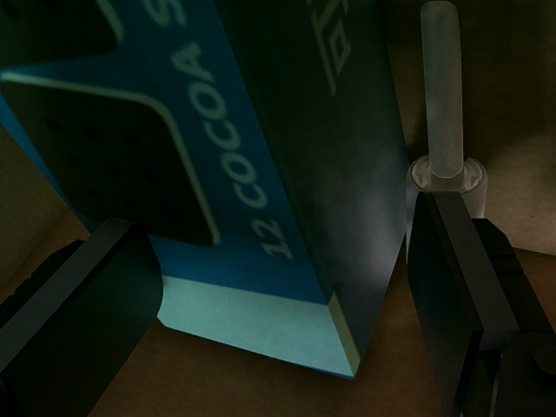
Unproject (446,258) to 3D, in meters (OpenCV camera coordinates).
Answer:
(0.027, 0.008, 0.098)

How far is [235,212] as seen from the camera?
9.2 centimetres

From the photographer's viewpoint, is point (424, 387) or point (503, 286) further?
point (424, 387)

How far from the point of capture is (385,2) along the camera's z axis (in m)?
0.108

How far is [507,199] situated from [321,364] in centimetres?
5.6

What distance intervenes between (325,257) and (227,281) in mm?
20

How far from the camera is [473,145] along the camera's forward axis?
0.417 ft

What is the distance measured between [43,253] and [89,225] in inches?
2.41

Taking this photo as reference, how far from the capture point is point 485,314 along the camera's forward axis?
8.8 centimetres

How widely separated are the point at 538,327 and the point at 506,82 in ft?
0.149

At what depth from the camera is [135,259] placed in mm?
105

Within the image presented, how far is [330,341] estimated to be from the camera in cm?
11.2

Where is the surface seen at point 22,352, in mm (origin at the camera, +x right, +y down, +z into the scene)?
(-34, 19, 82)

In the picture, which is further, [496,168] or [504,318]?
[496,168]

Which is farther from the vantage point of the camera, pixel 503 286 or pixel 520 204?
pixel 520 204

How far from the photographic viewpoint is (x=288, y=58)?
0.080m

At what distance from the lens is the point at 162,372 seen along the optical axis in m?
0.140
